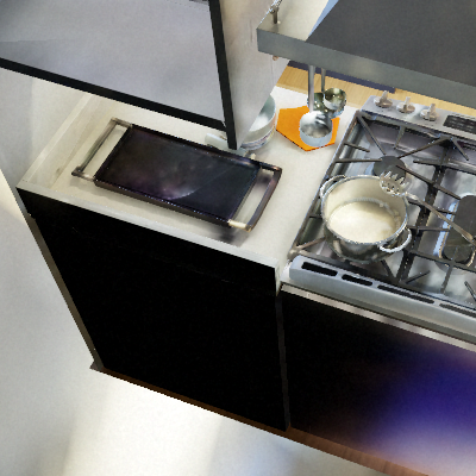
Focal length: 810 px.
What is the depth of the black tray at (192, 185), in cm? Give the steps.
Real span ≈ 51.8 cm
Edge pixels: (90, 148), (268, 202)
Span in the image = √((268 − 90)² + (202 − 148)²) = 186 px
Distance = focal length × real span / span in the image = 810 × 51.8 / 186 = 225.6 cm
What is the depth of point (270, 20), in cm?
133.0
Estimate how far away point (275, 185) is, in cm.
214.3
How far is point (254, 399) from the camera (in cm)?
258.3
